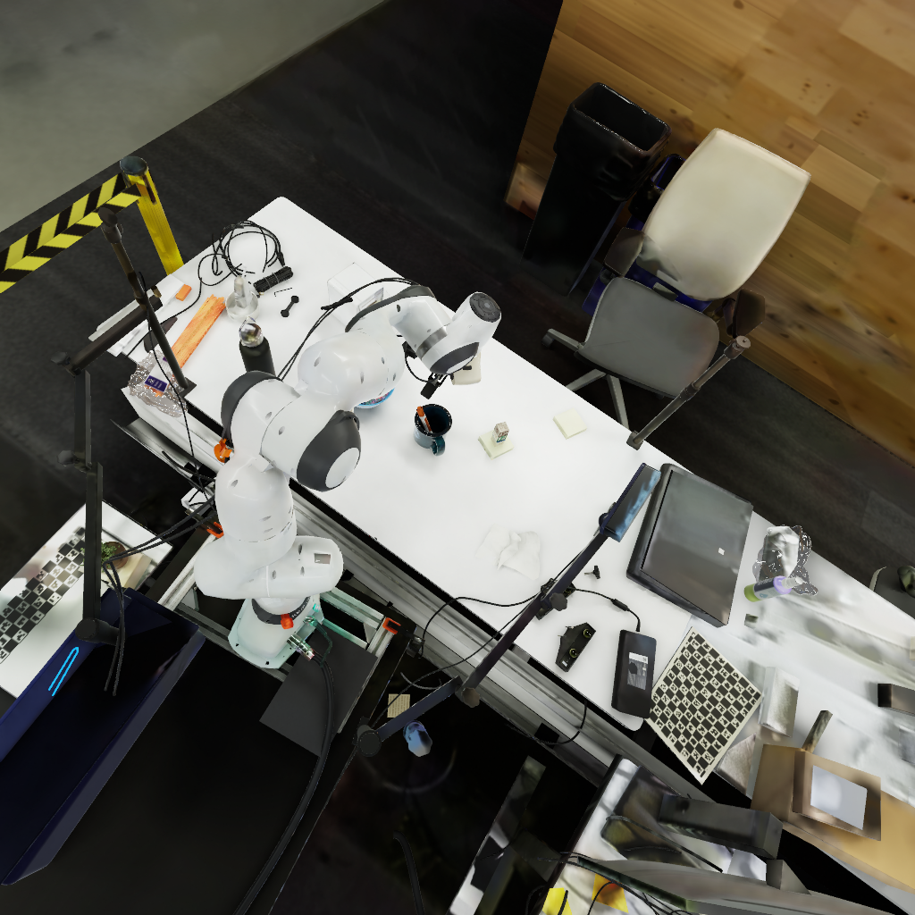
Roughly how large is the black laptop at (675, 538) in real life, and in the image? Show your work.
Actual size: about 30.7 cm
Opposite edges: (640, 527), (740, 561)
Size in the image = sqrt((740 - 640)^2 + (561 - 527)^2) = 106 px
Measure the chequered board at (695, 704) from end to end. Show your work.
Actual size: about 23.6 cm
Opposite edges: (658, 678), (737, 734)
Size in the image = sqrt((737 - 658)^2 + (734 - 678)^2) = 97 px
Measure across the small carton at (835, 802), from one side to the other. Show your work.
Actual size: about 13.4 cm
Opposite edges: (828, 824), (848, 766)
Size in the image = sqrt((848 - 828)^2 + (824 - 766)^2) = 61 px
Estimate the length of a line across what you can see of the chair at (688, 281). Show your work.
Actual size: about 63.3 cm
Opposite edges: (619, 231), (754, 328)
Size in the image = sqrt((754 - 619)^2 + (328 - 231)^2) = 166 px
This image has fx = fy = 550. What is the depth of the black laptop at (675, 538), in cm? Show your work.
Depth = focal length * actual size / size in the image = 550 * 30.7 / 106 = 159.3 cm
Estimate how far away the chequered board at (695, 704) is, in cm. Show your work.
Depth = focal length * actual size / size in the image = 550 * 23.6 / 97 = 133.8 cm
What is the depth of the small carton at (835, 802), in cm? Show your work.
Depth = focal length * actual size / size in the image = 550 * 13.4 / 61 = 120.8 cm
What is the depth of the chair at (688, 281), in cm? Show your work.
Depth = focal length * actual size / size in the image = 550 * 63.3 / 166 = 209.7 cm
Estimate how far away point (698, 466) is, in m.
2.653
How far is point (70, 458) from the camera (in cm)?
107.0
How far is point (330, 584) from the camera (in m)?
0.980
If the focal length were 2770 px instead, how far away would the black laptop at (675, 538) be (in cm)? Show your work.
Depth = focal length * actual size / size in the image = 2770 * 30.7 / 106 = 802.3 cm
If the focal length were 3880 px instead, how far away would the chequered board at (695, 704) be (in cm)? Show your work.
Depth = focal length * actual size / size in the image = 3880 * 23.6 / 97 = 944.0 cm
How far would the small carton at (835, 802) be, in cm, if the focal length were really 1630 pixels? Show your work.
Depth = focal length * actual size / size in the image = 1630 * 13.4 / 61 = 358.1 cm
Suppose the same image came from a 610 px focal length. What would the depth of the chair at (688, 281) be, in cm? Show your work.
Depth = focal length * actual size / size in the image = 610 * 63.3 / 166 = 232.6 cm
